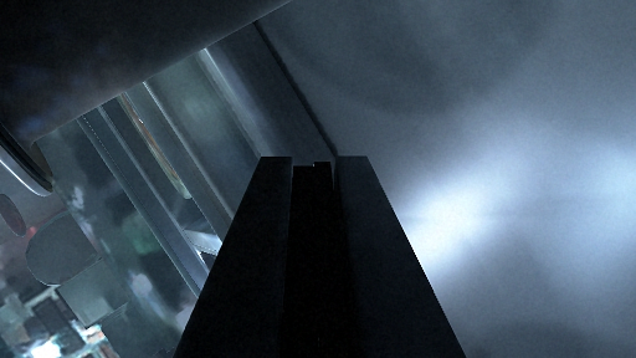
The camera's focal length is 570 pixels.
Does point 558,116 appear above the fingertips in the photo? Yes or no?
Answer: Yes
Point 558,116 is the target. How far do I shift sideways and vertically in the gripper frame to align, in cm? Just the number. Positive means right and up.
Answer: 11.5, -3.4
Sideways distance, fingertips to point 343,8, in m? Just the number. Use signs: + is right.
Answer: 0.022
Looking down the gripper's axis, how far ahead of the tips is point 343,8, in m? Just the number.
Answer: 0.314
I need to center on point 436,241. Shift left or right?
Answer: right
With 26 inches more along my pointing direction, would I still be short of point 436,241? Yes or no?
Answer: No
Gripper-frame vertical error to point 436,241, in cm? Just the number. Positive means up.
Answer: -17.3
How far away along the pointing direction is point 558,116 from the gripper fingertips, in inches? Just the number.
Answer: 7.5
